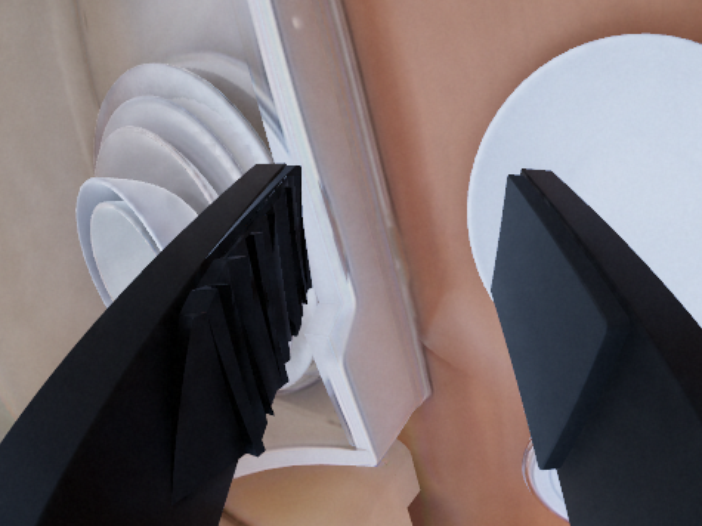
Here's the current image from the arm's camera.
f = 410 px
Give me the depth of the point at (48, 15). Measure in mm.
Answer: About 261mm.
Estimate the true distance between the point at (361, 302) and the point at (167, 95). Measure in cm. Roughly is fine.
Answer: It comes to 17cm.
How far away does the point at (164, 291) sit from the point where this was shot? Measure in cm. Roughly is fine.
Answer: Close to 4cm.
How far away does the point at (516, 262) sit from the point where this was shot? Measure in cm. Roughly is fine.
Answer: About 7cm.
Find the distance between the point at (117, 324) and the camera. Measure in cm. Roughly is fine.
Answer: Looks like 4cm.
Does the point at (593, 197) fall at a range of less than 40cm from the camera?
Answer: Yes.
